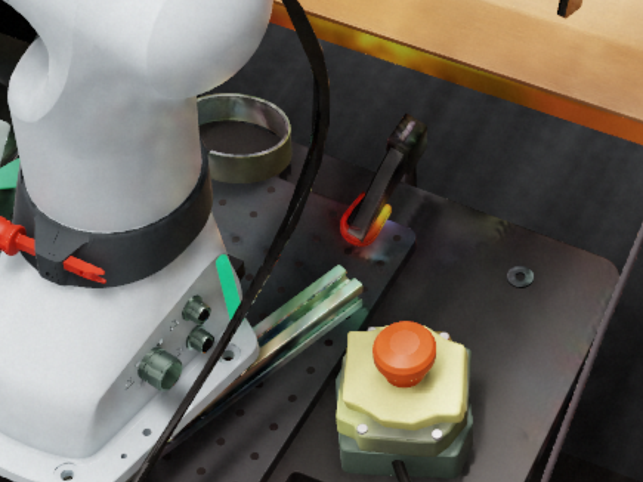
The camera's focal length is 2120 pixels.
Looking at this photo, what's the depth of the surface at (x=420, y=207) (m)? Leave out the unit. 1.5
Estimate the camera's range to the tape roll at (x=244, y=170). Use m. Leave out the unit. 1.5
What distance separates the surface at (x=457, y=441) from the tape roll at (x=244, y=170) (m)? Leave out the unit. 0.3
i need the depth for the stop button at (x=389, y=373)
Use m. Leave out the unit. 1.3
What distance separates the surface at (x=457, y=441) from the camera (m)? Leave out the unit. 1.4
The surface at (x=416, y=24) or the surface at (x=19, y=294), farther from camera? surface at (x=416, y=24)
